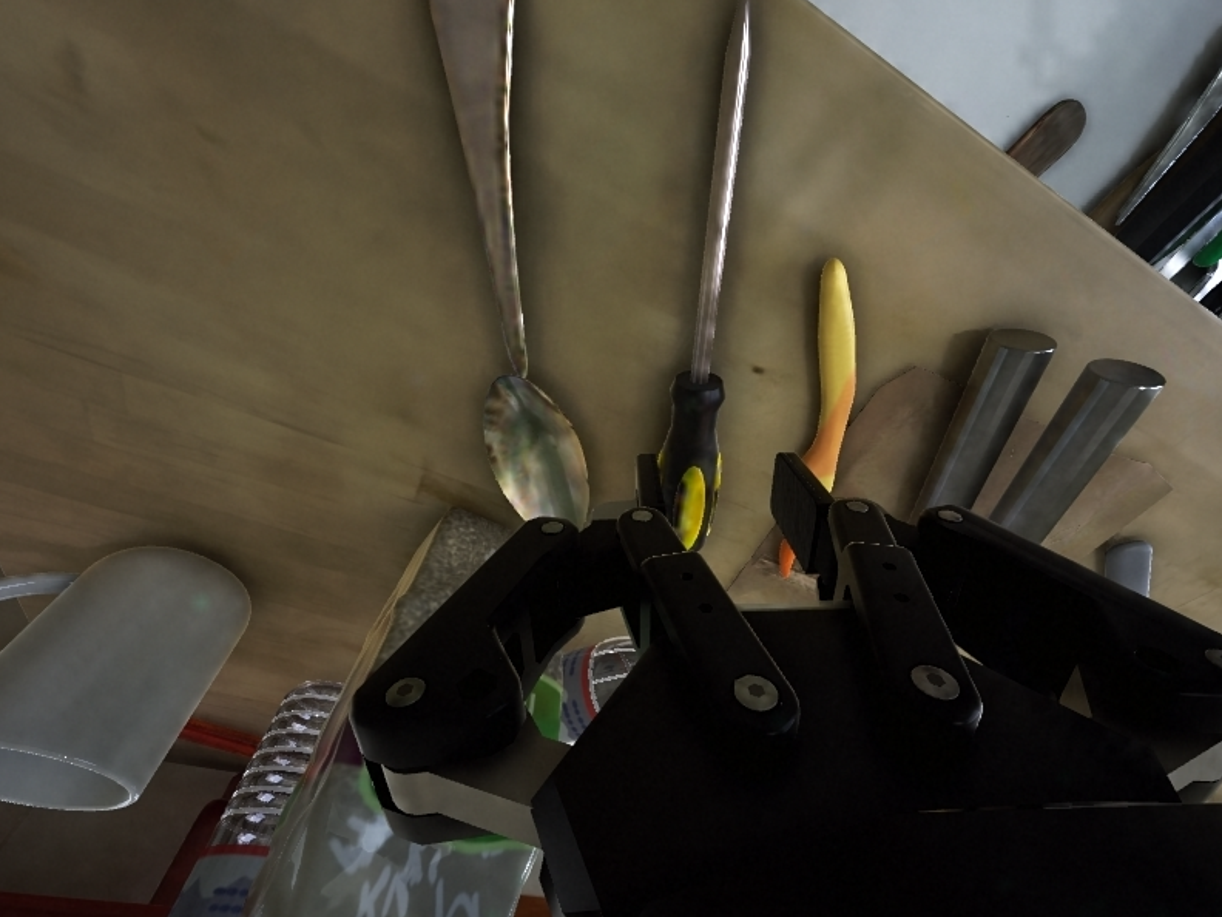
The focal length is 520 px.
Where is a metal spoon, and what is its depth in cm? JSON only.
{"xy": [469, 23], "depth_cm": 13.2}
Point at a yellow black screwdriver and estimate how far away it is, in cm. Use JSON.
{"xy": [693, 488], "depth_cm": 20.8}
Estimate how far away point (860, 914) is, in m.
0.033
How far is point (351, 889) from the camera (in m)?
0.147
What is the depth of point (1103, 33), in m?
0.287
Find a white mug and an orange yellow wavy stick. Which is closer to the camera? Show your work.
White mug: pixel (161, 613), depth ~ 24.1 cm
Orange yellow wavy stick: pixel (835, 412), depth ~ 20.6 cm
Comparison: 20.6 < 24.1
Closer: orange yellow wavy stick
